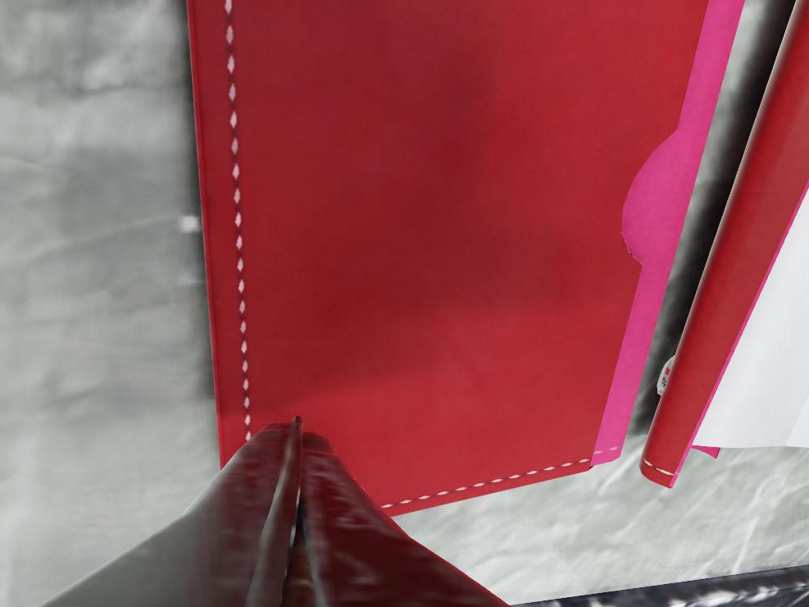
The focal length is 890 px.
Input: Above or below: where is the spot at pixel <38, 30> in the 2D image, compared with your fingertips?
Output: In the 2D image, the spot at pixel <38, 30> is above the fingertips.
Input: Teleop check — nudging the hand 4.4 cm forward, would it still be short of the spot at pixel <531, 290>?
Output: no
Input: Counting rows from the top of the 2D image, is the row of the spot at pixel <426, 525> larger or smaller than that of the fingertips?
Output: The row number is larger for the spot at pixel <426, 525>.
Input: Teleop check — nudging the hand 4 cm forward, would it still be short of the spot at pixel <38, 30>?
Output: no
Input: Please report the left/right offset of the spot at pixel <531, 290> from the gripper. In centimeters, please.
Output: Maybe 3.4 cm to the right.
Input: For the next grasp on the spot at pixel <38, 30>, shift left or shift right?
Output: Left for the spot at pixel <38, 30>.
